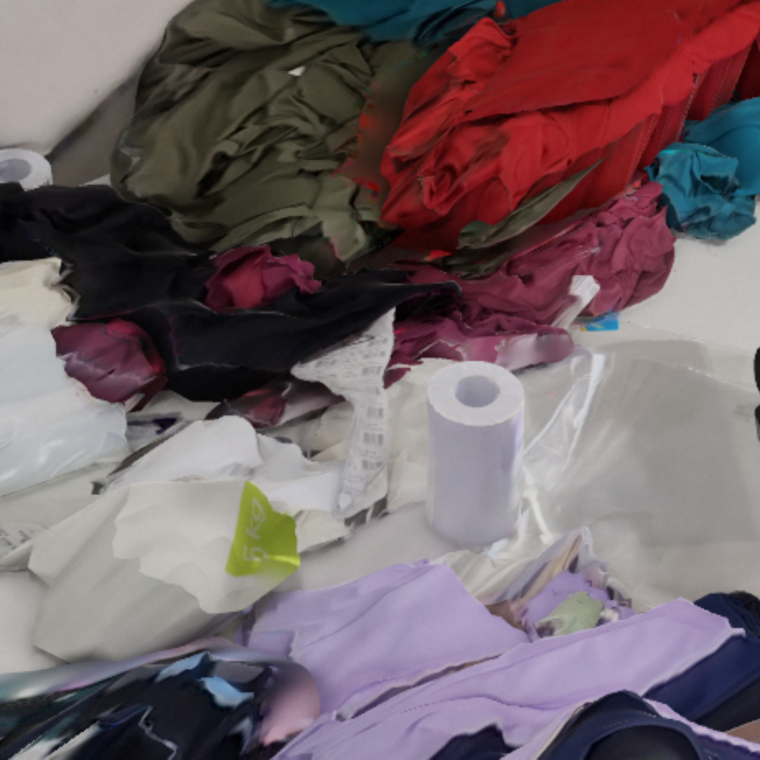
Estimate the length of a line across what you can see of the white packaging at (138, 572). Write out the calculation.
True span ≈ 24.6 cm
Endpoints: (36, 614), (283, 514)
Span in pixels = √((283 - 36)² + (614 - 514)²) = 266 px
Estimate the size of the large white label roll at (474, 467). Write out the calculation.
True span ≈ 18.1 cm
Endpoints: (473, 547), (476, 361)
Span in pixels = √((476 - 473)² + (547 - 361)²) = 186 px
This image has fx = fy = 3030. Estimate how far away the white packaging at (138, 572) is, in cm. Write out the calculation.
Depth = focal length × true span / span in pixels = 3030 × 24.6 / 266 = 280.2 cm
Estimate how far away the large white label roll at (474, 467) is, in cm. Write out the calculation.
Depth = focal length × true span / span in pixels = 3030 × 18.1 / 186 = 294.9 cm
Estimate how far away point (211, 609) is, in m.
2.707
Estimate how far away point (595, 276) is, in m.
3.155
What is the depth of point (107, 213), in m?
3.113
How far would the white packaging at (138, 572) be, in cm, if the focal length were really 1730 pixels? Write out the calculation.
Depth = focal length × true span / span in pixels = 1730 × 24.6 / 266 = 160.0 cm
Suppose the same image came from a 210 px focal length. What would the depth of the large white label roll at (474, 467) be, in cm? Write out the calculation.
Depth = focal length × true span / span in pixels = 210 × 18.1 / 186 = 20.4 cm
